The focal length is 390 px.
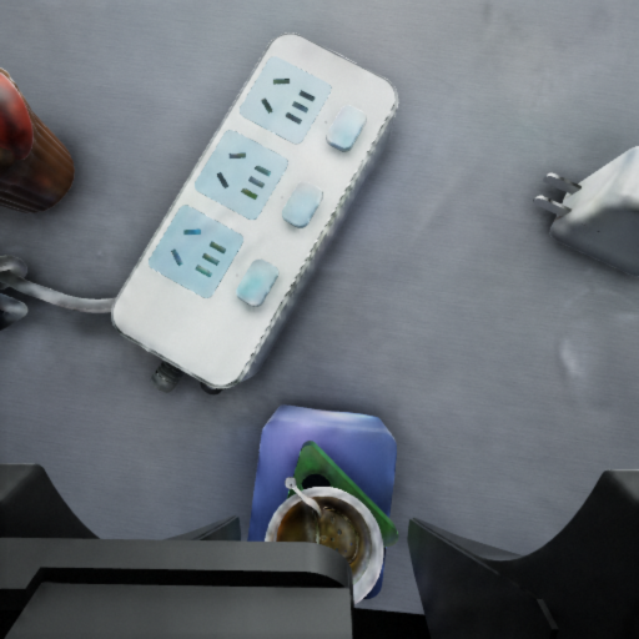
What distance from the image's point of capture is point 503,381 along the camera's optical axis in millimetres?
207

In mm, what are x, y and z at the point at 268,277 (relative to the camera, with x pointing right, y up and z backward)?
(-23, 19, -179)

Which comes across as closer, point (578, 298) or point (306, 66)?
point (306, 66)

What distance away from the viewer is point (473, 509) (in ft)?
0.664

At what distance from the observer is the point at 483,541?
20.1 cm

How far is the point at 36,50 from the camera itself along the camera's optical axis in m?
0.228

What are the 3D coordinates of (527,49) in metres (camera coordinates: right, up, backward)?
(0.117, 0.152, -0.222)

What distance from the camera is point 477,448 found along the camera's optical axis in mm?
205

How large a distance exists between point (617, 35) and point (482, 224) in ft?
0.438

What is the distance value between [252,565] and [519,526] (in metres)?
0.213

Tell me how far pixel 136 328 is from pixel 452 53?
22.5 centimetres

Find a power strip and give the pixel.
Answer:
[222, 318]

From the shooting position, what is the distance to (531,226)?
21.4 cm

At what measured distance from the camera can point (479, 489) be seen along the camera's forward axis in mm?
203

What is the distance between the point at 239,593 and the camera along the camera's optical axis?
0.036m

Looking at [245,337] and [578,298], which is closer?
[245,337]

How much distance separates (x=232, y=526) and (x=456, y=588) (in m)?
0.076

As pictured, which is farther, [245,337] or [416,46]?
[416,46]
